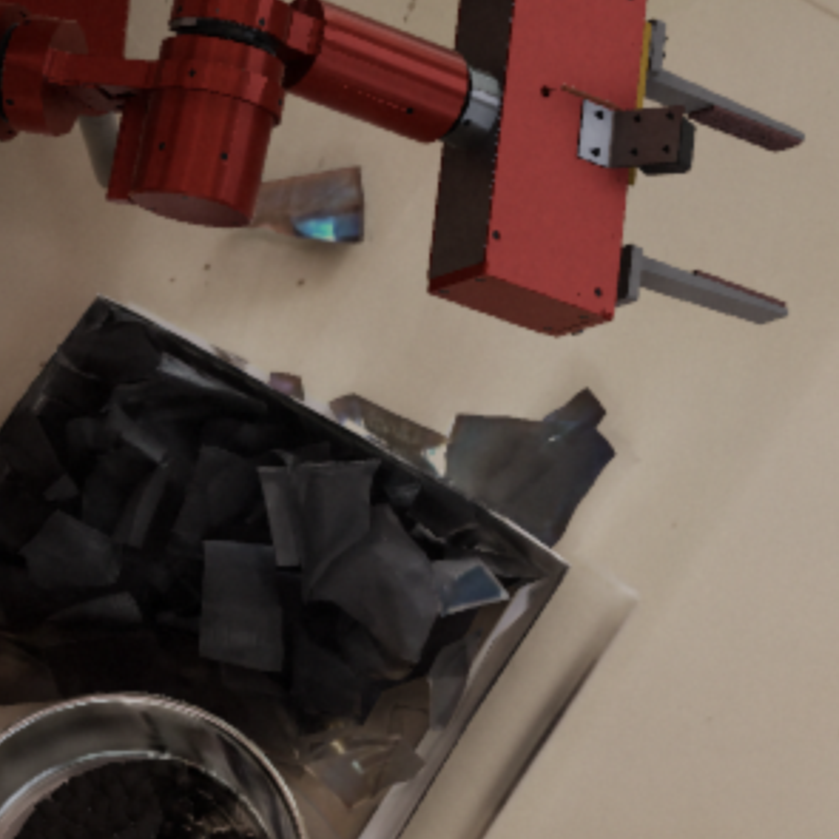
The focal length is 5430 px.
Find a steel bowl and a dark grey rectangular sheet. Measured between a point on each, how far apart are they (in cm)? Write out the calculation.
Steel bowl: pixel (49, 738), depth ≈ 291.3 cm
Dark grey rectangular sheet: pixel (251, 632), depth ≈ 291.5 cm
Offset in the image plane ≈ 12.2 cm
Depth offset = 291.5 - 291.3 = 0.2 cm
Total distance = √(offset in the image plane² + depth offset²) = √(12.2² + 0.2²) = 12.2 cm
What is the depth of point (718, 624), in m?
2.97
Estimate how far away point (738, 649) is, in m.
2.97
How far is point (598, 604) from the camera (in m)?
2.98
